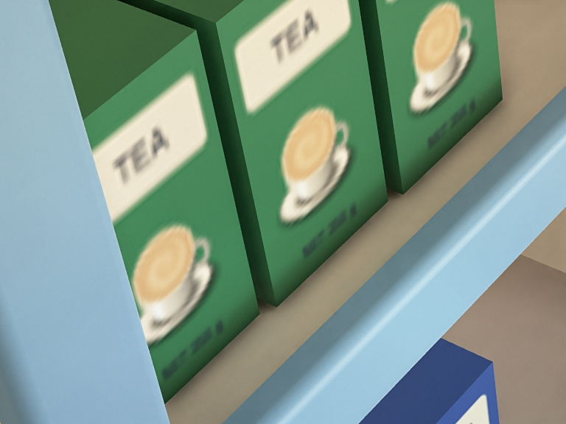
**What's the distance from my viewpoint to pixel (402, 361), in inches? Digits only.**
33.8

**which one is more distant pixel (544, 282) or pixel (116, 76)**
pixel (544, 282)

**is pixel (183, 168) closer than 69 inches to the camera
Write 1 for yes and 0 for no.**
1

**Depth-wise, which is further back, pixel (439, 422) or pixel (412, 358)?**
pixel (439, 422)

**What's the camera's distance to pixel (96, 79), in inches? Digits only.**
29.1

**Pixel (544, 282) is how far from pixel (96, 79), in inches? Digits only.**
27.3

